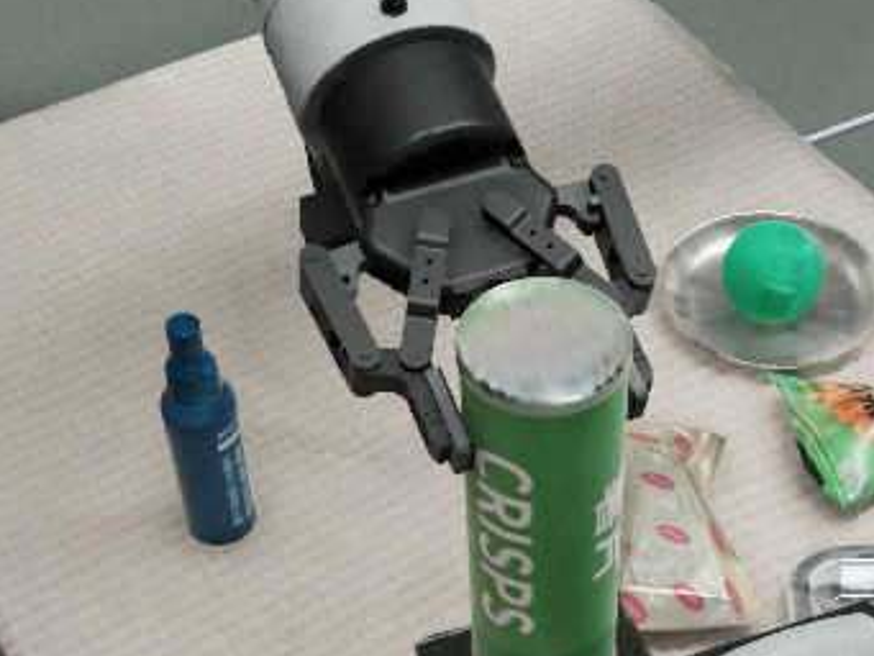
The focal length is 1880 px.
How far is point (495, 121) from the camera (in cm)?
75.2
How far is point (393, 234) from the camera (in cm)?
74.4
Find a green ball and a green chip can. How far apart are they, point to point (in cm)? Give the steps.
Green ball: at (785, 280), depth ≈ 110.9 cm
Green chip can: at (560, 647), depth ≈ 78.8 cm
Offset in the image plane ≈ 22.4 cm
Depth offset = 110.9 - 78.8 = 32.1 cm
Distance = √(offset in the image plane² + depth offset²) = √(22.4² + 32.1²) = 39.1 cm
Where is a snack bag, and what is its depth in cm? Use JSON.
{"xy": [852, 454], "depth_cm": 103.7}
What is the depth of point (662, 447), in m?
1.046
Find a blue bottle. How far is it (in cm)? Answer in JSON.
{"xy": [219, 465], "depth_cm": 98.7}
